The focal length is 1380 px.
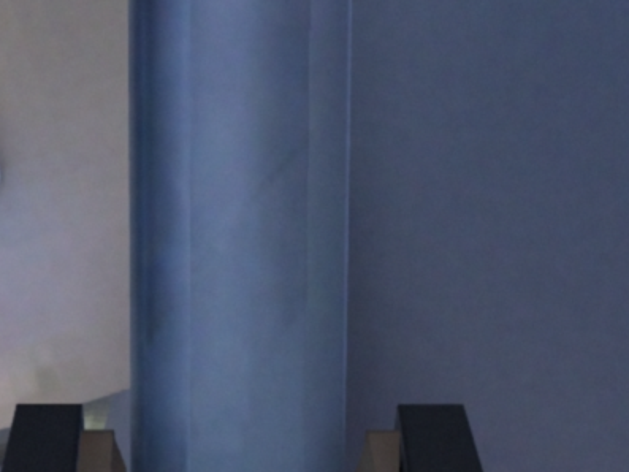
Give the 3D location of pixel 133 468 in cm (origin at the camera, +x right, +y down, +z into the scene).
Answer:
(-1.2, 1.5, 8.9)

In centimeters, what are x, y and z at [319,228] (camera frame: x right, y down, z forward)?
(0.0, 0.0, 8.4)

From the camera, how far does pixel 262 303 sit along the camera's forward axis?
0.271ft

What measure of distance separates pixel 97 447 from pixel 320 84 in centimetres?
2.6

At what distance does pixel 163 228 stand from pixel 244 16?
14 millimetres

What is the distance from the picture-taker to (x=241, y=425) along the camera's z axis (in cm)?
8.3

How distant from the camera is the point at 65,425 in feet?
0.27

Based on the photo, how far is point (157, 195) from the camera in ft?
0.27

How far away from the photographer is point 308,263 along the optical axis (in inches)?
3.29

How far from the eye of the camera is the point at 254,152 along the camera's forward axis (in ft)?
0.27

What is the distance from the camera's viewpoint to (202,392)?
0.274 ft

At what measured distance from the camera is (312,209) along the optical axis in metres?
0.08

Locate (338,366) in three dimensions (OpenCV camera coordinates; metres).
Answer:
(0.001, 0.008, 0.087)

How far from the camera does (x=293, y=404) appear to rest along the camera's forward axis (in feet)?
0.28
